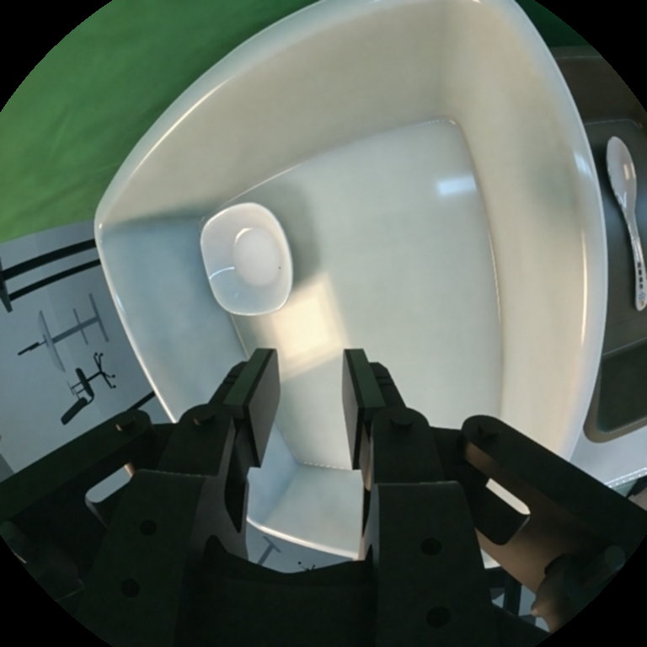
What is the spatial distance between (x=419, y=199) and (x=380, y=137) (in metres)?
0.070

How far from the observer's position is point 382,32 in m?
0.074

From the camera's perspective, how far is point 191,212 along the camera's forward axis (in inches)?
11.32

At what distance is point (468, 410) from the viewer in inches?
10.76

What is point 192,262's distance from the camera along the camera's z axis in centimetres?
31.6

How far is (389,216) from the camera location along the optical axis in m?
0.230

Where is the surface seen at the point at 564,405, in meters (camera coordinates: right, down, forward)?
(0.133, 0.046, 0.100)

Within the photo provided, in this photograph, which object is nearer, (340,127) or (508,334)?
(340,127)

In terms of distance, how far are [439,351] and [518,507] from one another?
185 millimetres

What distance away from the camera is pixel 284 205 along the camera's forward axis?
26.6cm

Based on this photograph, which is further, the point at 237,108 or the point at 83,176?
the point at 83,176

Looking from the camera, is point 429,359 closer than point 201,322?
Yes

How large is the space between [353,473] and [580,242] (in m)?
0.429

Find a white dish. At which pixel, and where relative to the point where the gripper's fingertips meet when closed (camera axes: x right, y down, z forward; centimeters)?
[264, 281], offset (-6.6, -7.0, 22.1)

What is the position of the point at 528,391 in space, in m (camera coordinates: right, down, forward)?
(0.160, 0.053, 0.160)

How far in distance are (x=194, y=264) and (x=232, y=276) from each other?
0.195 feet

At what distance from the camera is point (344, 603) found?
0.060 ft

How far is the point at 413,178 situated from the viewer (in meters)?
0.207
